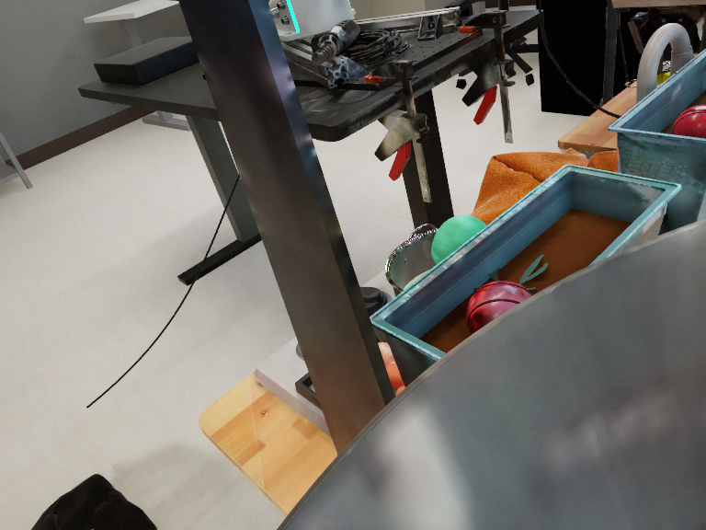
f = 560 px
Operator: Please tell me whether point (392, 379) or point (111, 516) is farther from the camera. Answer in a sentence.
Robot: Of point (392, 379) and point (111, 516), the more distant from the viewpoint is point (111, 516).
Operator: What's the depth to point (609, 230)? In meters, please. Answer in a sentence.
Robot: Point (609, 230) appears at a camera distance of 0.483 meters.
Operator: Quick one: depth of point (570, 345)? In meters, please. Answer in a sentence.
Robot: Judging by eye, point (570, 345) is 0.293 meters from the camera.
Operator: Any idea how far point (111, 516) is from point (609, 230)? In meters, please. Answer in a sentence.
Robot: distance from point (111, 516) to point (609, 230) is roughly 1.089 meters
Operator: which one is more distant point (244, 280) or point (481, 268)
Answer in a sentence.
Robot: Ranking point (244, 280) and point (481, 268) by depth, the farther comes out as point (244, 280).
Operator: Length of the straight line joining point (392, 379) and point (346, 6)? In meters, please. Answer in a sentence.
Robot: The distance from point (392, 379) to point (346, 6) is 0.912 meters.
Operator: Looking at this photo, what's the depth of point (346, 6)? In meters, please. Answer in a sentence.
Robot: Point (346, 6) appears at a camera distance of 1.162 meters.
